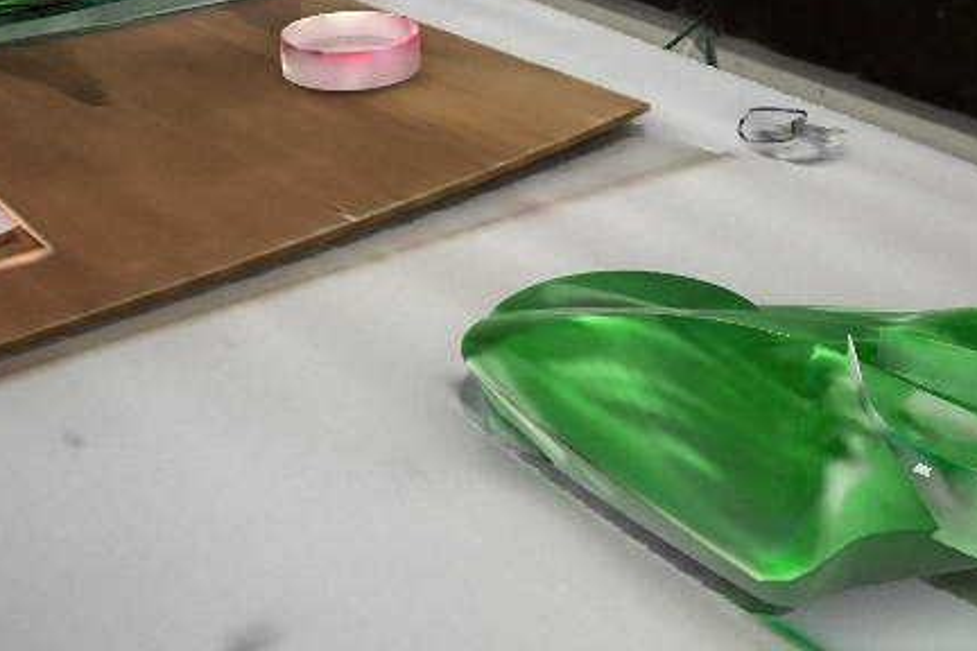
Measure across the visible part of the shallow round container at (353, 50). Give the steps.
True span ≈ 5.2 cm
Opposite edges: (281, 50), (420, 50)
Span in the image = 420 − 281 = 139 px
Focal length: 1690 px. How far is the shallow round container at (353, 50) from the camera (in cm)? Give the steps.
Depth = focal length × true span ÷ span in the image = 1690 × 5.2 ÷ 139 = 63.2 cm
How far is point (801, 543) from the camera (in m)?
0.34
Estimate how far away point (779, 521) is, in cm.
34.6
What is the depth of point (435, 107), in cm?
60.2
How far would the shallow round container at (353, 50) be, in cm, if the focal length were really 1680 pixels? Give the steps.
Depth = focal length × true span ÷ span in the image = 1680 × 5.2 ÷ 139 = 62.8 cm
